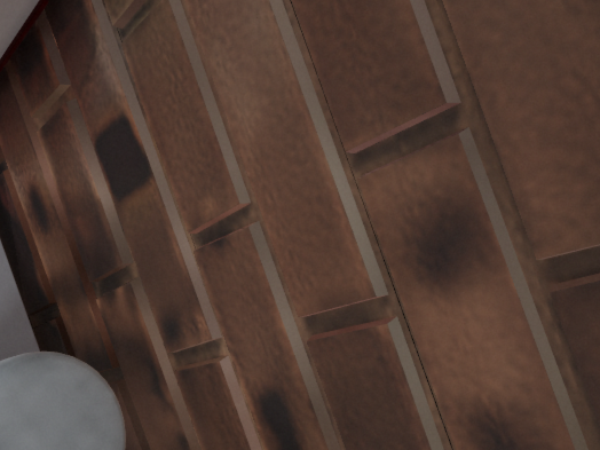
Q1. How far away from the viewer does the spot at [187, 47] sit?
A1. Roughly 33.7 cm from the viewpoint.

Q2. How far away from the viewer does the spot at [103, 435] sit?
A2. Roughly 31.7 cm from the viewpoint.

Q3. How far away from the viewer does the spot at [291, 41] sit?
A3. Roughly 29.6 cm from the viewpoint.

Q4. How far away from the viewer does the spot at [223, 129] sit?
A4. Roughly 33.7 cm from the viewpoint.

